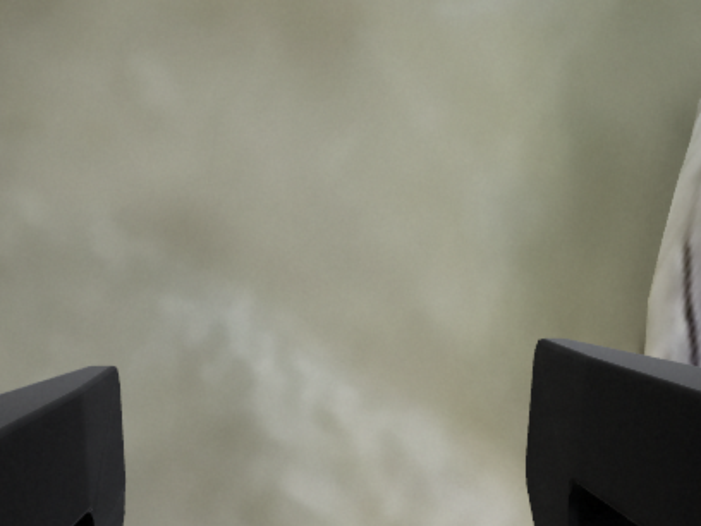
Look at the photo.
What distance separates point column 31, row 406 from point column 66, row 375, in m? -> ~0.017 metres
what depth is point column 694, row 148 at
Answer in m. -> ~0.250 metres
Checking: how far is point column 605, row 509 from my camera right now, in m? -> ~0.088 metres
I want to know how far point column 31, row 406 is from the camera. Answer in m. -> ~0.073 metres
point column 66, row 375 or point column 689, row 446 nearer to camera -> Point column 689, row 446
